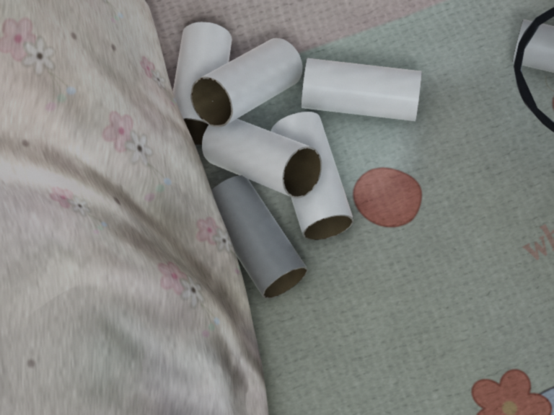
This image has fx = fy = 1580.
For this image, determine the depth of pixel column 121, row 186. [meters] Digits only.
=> 1.20
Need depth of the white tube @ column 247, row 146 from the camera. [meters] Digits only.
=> 1.26
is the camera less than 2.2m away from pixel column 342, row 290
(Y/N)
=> Y
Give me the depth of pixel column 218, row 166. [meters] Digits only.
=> 1.33
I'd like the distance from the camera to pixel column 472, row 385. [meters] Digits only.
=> 1.25
